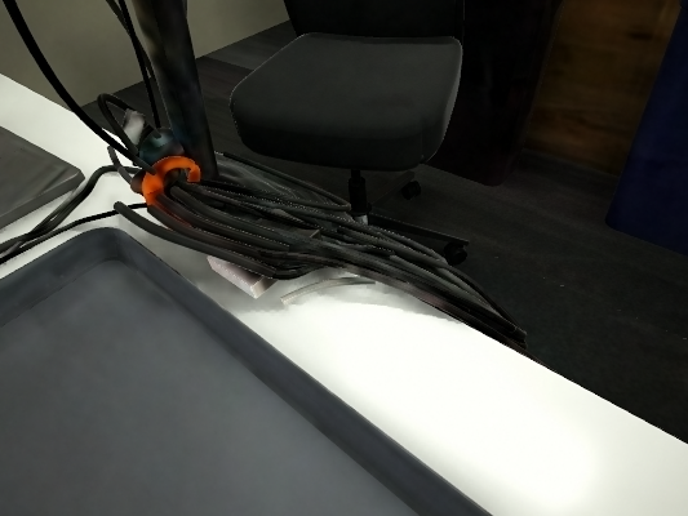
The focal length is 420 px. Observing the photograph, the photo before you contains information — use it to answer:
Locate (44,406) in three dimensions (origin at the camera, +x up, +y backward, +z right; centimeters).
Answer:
(-7.8, -22.4, -15.7)

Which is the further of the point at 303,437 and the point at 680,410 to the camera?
the point at 680,410

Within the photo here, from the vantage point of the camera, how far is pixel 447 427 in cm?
19.6

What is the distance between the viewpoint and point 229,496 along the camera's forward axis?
0.183m

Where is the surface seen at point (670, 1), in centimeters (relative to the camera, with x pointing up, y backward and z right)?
(71.7, -114.3, 91.5)

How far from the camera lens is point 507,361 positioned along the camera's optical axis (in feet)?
0.711

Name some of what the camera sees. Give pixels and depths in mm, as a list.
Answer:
- cable (13, 14): 181 mm

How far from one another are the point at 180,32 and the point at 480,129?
1354 mm

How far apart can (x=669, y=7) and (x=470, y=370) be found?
4.852ft

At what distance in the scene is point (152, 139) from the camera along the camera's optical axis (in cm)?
28.5

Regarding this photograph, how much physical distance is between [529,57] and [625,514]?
130.9cm

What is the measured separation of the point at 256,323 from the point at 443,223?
1.247 metres

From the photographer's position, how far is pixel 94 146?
0.433m

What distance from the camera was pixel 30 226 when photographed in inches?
13.61

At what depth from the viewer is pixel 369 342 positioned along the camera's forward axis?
0.234m

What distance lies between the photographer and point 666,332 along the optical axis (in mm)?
1044

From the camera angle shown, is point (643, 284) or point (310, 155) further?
point (643, 284)

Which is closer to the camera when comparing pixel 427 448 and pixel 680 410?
pixel 427 448
